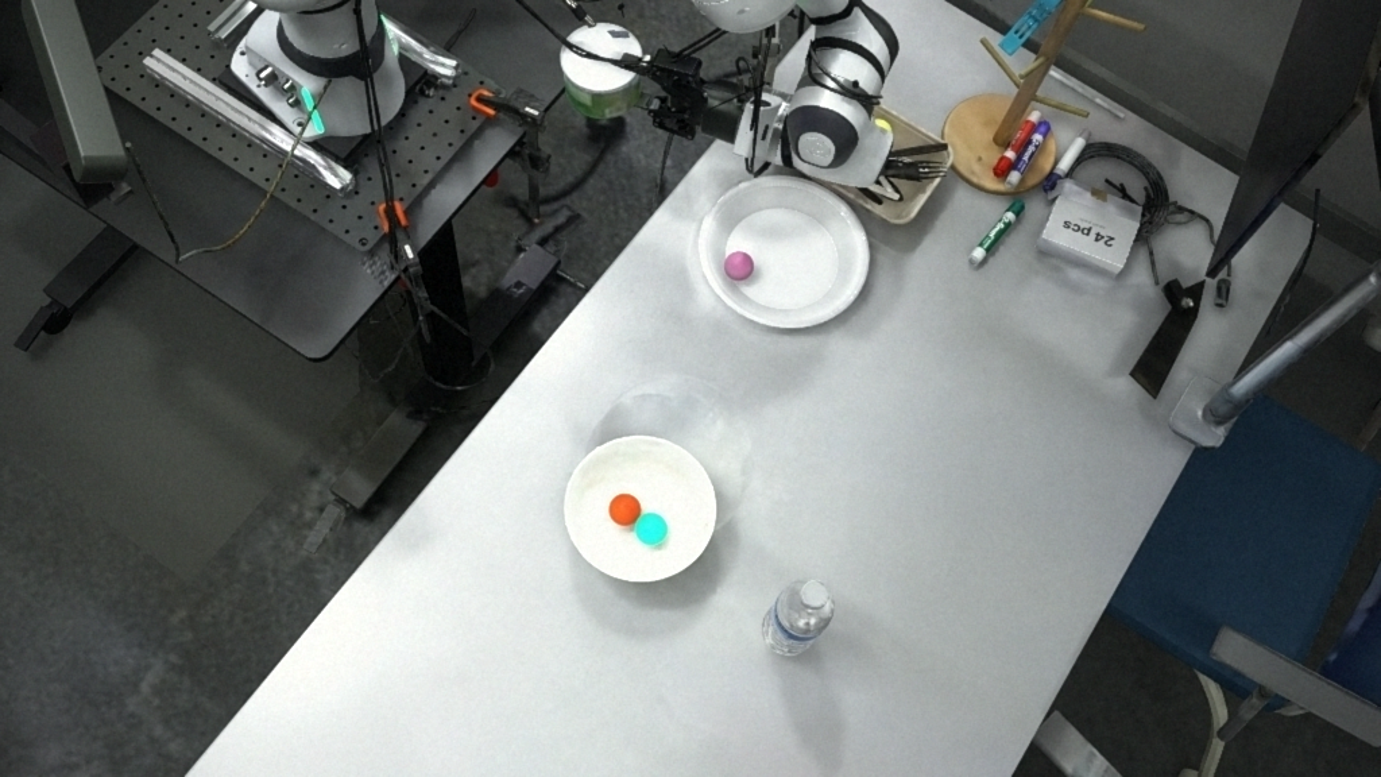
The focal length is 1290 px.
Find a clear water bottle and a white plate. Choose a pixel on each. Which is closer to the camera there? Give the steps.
Clear water bottle: pixel (790, 633), depth ≈ 141.1 cm
White plate: pixel (811, 285), depth ≈ 171.9 cm
Comparison: 141.1 < 171.9
Answer: clear water bottle
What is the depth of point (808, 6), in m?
1.48
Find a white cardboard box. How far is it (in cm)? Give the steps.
Position in the image: (1101, 247)
Opposite edges: (1049, 212), (1132, 243)
Size in the image = √((1132 − 1049)² + (243 − 212)²) = 89 px
Real size ≈ 12.0 cm
Depth = focal length × real size ÷ size in the image = 1290 × 12.0 ÷ 89 = 173.9 cm
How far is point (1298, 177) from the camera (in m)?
1.37
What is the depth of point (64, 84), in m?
0.99
